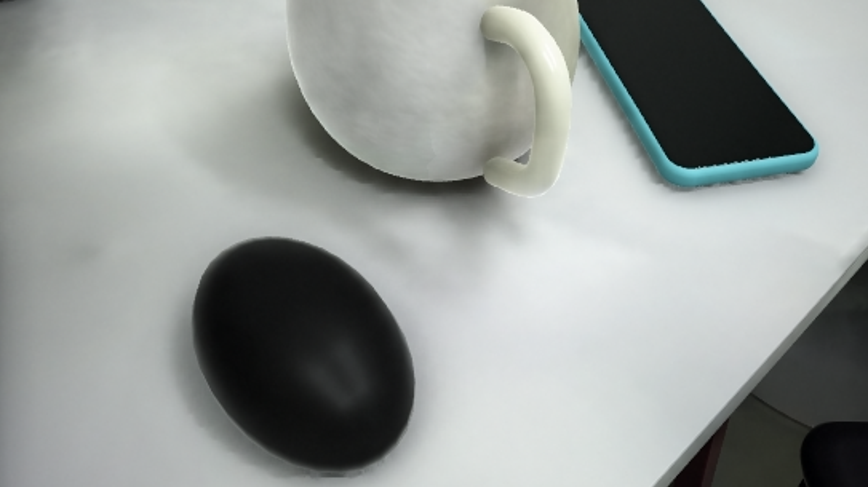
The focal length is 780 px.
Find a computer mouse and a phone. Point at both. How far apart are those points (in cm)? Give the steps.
Computer mouse: pixel (278, 353), depth ≈ 22.5 cm
Phone: pixel (668, 75), depth ≈ 35.7 cm
Gap in the image plane ≈ 18.2 cm
Depth gap = 35.7 - 22.5 = 13.2 cm
Total distance = sqrt(gap in the image plane^2 + depth gap^2) = sqrt(18.2^2 + 13.2^2) = 22.5 cm
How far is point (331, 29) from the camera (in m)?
0.261
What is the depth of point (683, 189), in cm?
32.1
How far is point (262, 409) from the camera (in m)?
0.223
